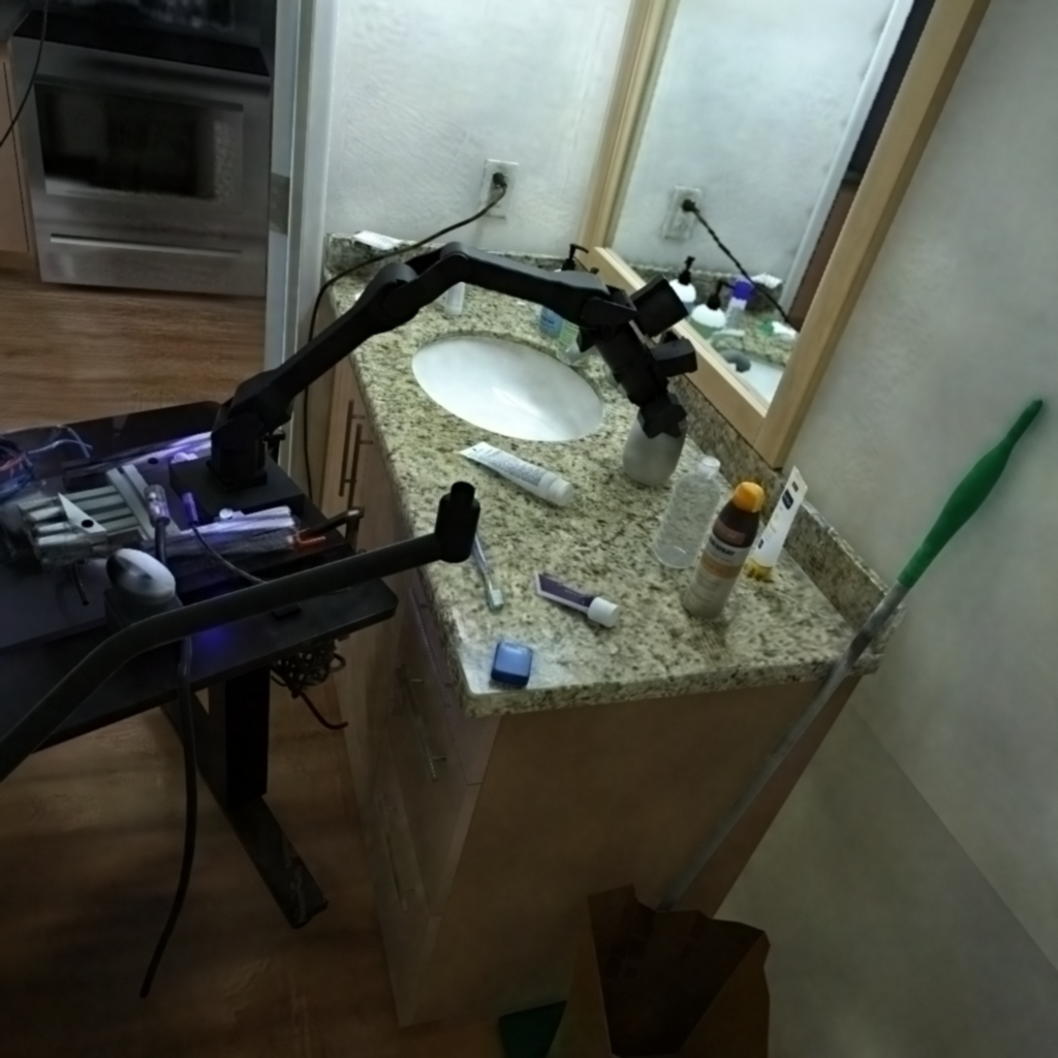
Let's figure out how wide the sunscreen bottle located at <720, 552> is.

5.1 centimeters

Which is closer to where the photo was taken from, the sunscreen bottle located at <720, 552> or the cabinet drawer located at <409, 733>?

the sunscreen bottle

Any idea how wide the clear bottle located at <688, 522> is?

6.0 centimeters

Distance of the black power cord located at <499, 178> relative to the white tube located at <766, 553>?

102.6 centimeters

